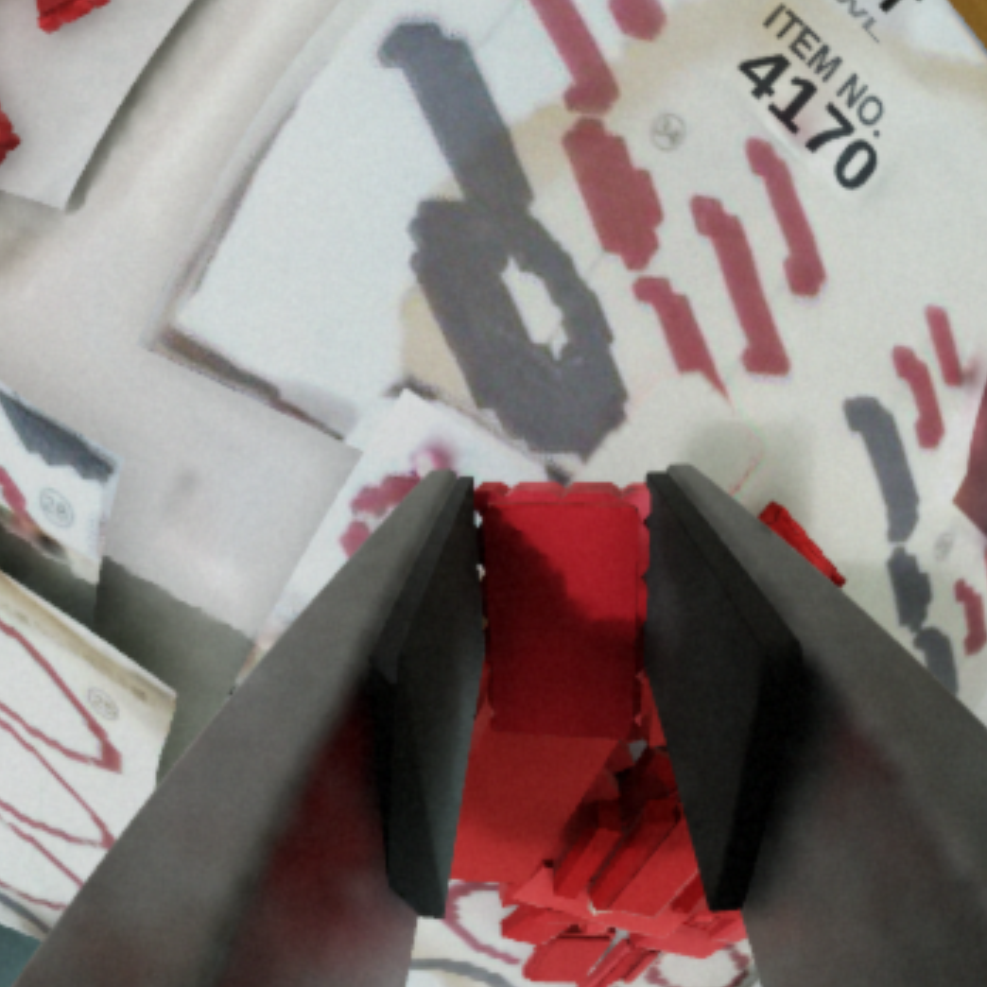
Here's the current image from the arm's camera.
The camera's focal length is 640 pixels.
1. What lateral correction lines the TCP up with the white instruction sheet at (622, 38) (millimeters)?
right by 14 millimeters
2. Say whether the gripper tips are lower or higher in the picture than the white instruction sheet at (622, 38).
lower
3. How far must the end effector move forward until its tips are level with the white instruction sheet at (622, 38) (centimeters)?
4.8 centimeters
